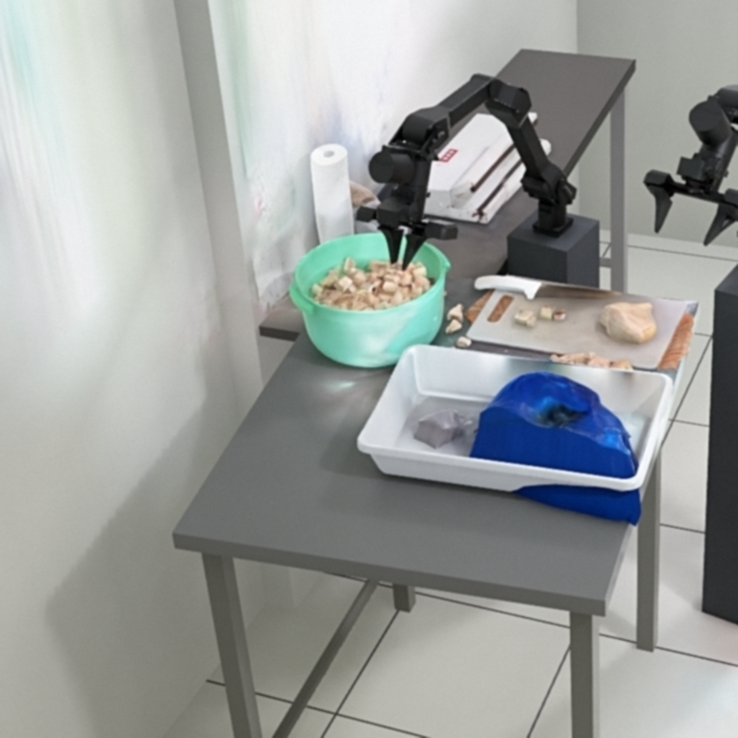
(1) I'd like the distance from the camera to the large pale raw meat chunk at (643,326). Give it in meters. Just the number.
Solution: 3.12
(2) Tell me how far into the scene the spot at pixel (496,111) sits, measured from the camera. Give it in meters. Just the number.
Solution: 3.23
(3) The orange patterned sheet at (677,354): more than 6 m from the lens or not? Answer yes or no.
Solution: no
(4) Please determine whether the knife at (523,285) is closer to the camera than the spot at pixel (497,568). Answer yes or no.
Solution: no
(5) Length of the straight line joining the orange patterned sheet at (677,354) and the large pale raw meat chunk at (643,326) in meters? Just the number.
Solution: 0.08
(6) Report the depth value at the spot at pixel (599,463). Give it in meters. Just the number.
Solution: 2.73
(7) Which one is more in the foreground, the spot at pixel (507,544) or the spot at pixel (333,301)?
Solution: spot at pixel (507,544)
